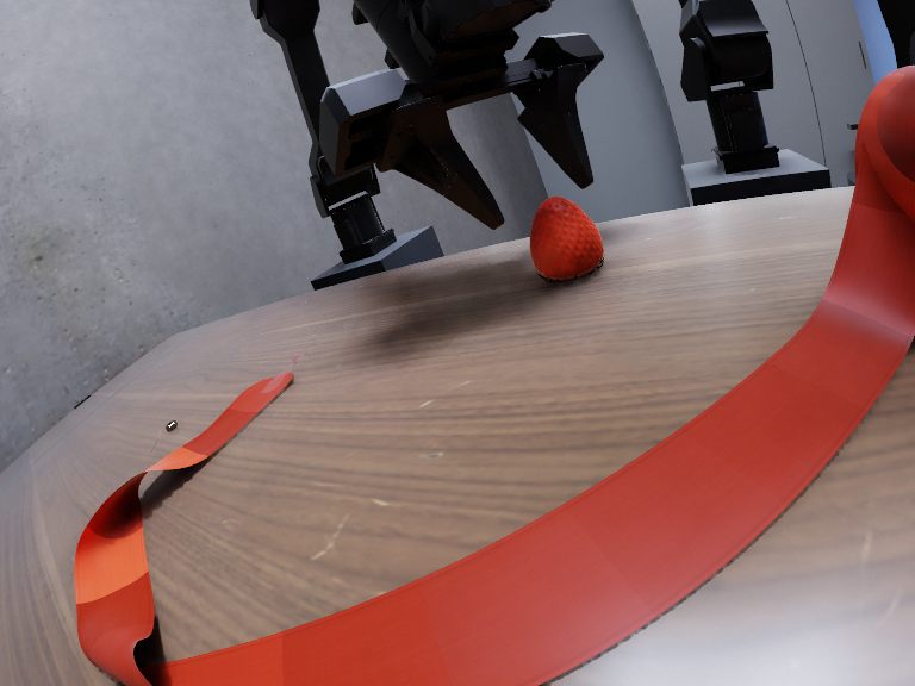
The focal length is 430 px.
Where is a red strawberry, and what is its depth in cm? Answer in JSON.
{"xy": [559, 250], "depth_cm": 22.2}
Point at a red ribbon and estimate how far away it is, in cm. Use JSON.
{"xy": [612, 554], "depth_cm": 8.4}
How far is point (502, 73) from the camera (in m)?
0.23
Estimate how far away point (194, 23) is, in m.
0.79
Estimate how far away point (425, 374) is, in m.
0.20
